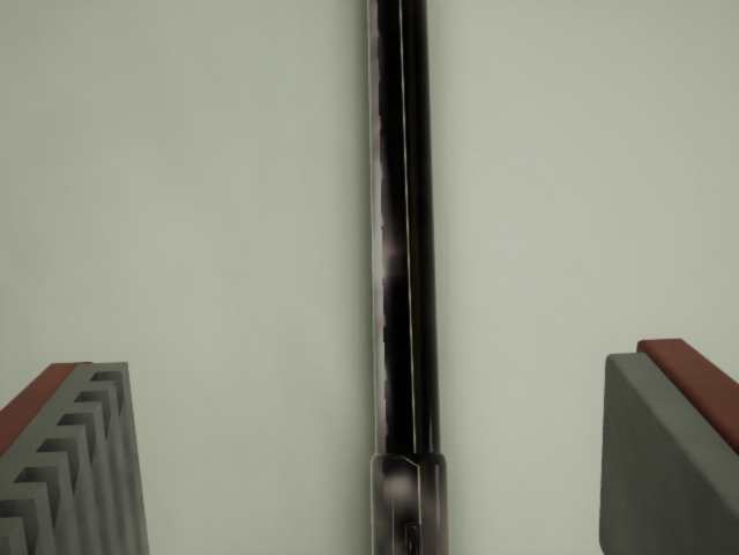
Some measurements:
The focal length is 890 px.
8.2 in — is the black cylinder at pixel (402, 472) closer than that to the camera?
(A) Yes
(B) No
(A)
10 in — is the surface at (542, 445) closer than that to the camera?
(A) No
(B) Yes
(B)
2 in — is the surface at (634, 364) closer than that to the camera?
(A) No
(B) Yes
(A)
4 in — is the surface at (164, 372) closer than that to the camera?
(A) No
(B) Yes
(A)
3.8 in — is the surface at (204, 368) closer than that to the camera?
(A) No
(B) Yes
(A)
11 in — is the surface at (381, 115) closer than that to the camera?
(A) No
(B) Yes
(B)
